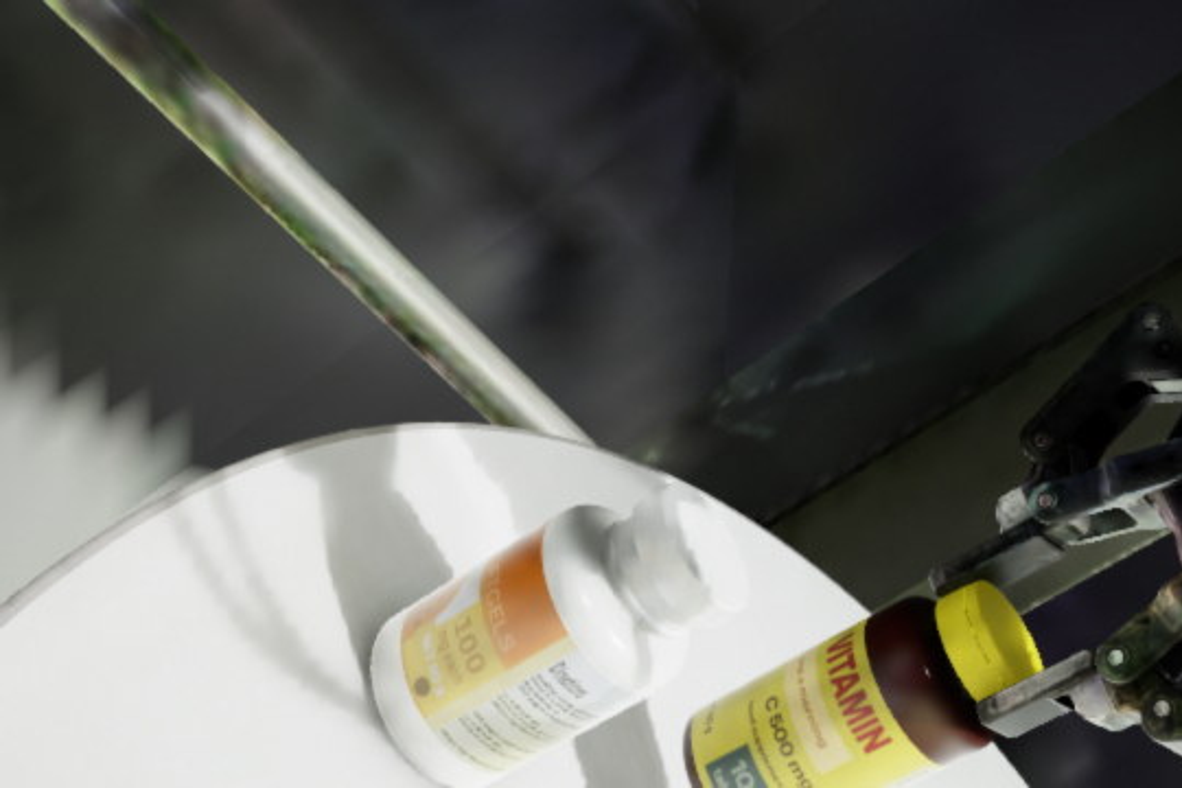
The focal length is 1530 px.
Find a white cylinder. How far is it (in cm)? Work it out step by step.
Position in the image: (705, 589)
Opposite edges: (654, 491), (725, 619)
Size in the image = sqrt((725 - 654)^2 + (619 - 491)^2) = 146 px
Real size ≈ 4.0 cm
Depth = focal length * real size / size in the image = 1530 * 4.0 / 146 = 41.9 cm
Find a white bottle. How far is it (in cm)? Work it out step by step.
Position in the image: (561, 594)
Opposite edges: (477, 564), (572, 737)
Size in the image = sqrt((572 - 477)^2 + (737 - 564)^2) = 197 px
Real size ≈ 5.5 cm
Depth = focal length * real size / size in the image = 1530 * 5.5 / 197 = 42.7 cm
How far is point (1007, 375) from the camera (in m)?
1.06
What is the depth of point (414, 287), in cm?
91.1
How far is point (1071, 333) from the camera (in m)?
1.04
